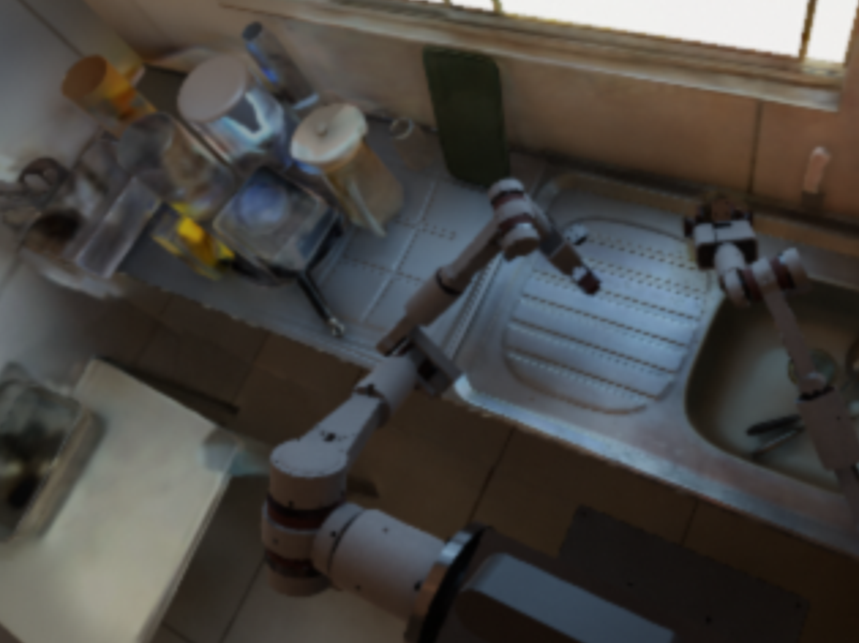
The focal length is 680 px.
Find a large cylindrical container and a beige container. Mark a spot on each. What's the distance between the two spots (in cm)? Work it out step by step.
Large cylindrical container: pixel (230, 83), depth ≈ 142.4 cm
Beige container: pixel (355, 181), depth ≈ 133.4 cm
Offset in the image plane ≈ 36.5 cm
Depth offset = 142.4 - 133.4 = 9.0 cm
Straight-line distance = √(offset in the image plane² + depth offset²) = √(36.5² + 9.0²) = 37.6 cm
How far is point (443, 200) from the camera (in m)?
1.442
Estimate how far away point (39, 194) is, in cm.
162.7
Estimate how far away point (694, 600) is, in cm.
155.2
